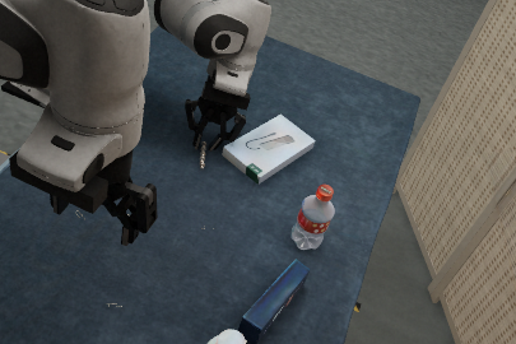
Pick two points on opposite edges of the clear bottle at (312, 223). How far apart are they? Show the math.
True size: about 5.8 cm
Opposite edges: (297, 217), (325, 229)
Size in the image = sqrt((325 - 297)^2 + (229 - 217)^2) = 30 px
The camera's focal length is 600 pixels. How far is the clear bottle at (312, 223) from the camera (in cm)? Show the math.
Distance = focal length * true size / size in the image = 600 * 5.8 / 30 = 116.0 cm
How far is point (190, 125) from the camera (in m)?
1.24
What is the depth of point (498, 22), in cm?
176.2
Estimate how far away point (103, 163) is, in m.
0.58
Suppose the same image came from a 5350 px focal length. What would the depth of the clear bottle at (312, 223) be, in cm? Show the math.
Distance = focal length * true size / size in the image = 5350 * 5.8 / 30 = 1034.3 cm
